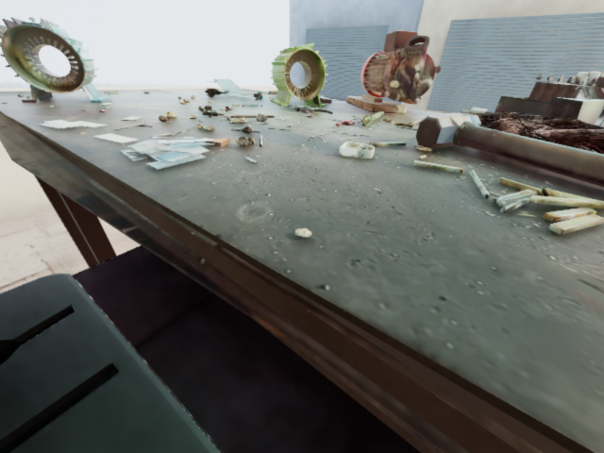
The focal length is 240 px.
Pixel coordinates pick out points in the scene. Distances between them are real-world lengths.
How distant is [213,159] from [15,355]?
0.245 m

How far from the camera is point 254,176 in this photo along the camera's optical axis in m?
0.222

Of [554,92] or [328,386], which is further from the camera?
[554,92]

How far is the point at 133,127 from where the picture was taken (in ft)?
1.206

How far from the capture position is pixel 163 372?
28.2cm

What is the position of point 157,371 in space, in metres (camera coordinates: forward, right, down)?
(0.283, -0.163, 0.165)

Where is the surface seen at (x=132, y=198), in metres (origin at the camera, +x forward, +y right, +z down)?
(0.202, -0.136, -0.023)

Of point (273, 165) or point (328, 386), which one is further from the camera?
point (328, 386)

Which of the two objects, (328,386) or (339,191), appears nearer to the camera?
(339,191)

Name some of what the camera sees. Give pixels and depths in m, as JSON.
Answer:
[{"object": "pale yellow strip", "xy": [593, 204], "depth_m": 0.174}, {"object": "green finned motor housing", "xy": [298, 54], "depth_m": 0.622}, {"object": "electric motor", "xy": [395, 65], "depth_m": 0.585}]

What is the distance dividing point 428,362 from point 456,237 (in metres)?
0.092

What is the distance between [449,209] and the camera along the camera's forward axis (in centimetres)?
17.9

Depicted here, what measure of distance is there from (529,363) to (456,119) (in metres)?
0.329

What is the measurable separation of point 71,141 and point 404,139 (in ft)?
1.458

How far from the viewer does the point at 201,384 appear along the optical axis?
27.1cm

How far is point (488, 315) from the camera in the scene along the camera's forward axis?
99 millimetres

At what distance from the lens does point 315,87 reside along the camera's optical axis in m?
0.677

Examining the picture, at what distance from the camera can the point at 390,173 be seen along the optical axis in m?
0.243
